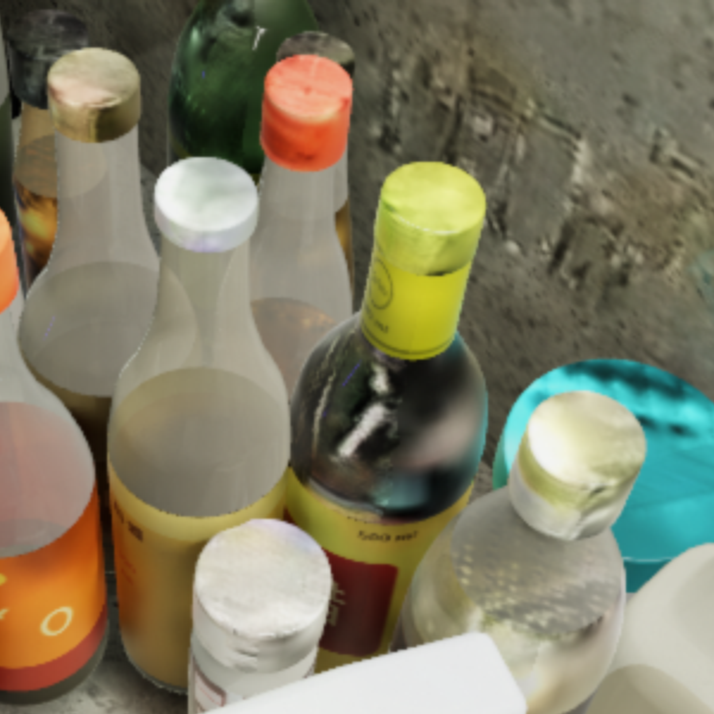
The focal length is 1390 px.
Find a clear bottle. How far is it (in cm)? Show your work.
Position in the image: (213, 479)
Endpoints: (107, 426), (290, 426)
Apparent span = 290 - 107 = 183 px
True span ~ 6.0 cm
Depth = focal length * true span / apparent span = 1390 * 6.0 / 183 = 45.6 cm
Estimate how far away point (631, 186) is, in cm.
48.5
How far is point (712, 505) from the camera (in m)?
0.477
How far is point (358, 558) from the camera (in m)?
0.485
